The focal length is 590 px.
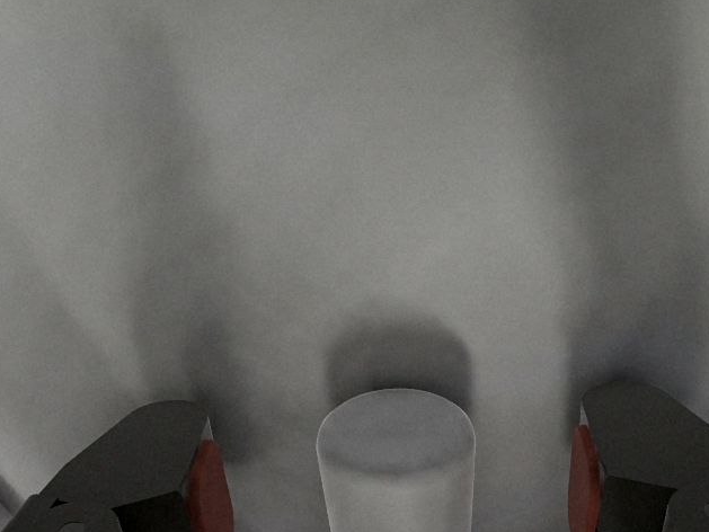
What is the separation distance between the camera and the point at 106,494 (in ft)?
0.399

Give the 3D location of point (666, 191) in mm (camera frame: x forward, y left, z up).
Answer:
(140, -83, 19)

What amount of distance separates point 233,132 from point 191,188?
2.0 cm

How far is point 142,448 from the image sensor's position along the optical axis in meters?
0.142

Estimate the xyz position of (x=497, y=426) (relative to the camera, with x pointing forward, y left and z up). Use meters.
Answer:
(0.169, -0.042, -0.049)

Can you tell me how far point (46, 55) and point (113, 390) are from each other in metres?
0.104

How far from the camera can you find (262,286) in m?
0.159

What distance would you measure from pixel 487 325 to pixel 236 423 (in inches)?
3.24

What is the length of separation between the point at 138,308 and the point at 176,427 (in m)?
0.037

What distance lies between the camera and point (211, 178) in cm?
15.0

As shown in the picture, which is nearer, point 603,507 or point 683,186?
point 603,507

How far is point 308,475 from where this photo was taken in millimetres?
181

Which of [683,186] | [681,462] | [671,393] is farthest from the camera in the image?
[671,393]

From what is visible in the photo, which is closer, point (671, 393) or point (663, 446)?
point (663, 446)

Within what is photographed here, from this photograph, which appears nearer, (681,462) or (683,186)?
(681,462)

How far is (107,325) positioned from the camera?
0.556 ft

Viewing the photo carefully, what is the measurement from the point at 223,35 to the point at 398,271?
76 millimetres

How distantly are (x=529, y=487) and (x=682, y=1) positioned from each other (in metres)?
0.152

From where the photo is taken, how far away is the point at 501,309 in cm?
15.5

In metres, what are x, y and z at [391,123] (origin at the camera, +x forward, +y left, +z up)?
(0.141, -0.009, 0.035)

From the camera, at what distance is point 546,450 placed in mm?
171

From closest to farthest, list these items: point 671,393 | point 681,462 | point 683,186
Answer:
point 681,462
point 683,186
point 671,393

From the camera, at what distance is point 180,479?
0.422 feet
